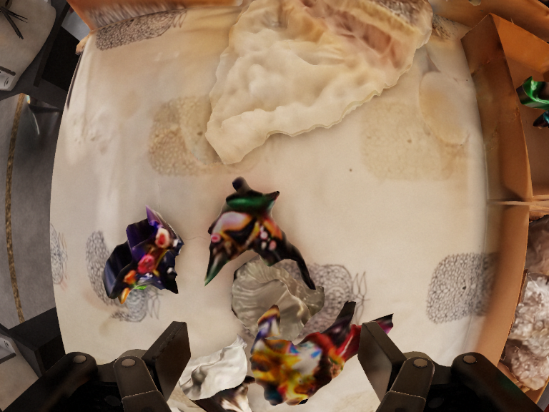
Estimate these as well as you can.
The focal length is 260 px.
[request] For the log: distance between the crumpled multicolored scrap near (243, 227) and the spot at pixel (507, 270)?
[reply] 28.2 centimetres
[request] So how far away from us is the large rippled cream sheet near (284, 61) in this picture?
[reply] 20.6 centimetres
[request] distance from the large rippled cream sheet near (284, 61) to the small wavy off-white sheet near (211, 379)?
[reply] 29.9 centimetres
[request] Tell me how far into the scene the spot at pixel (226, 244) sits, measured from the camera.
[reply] 21.1 centimetres
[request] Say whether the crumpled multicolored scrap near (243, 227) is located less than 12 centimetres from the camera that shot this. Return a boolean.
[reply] False
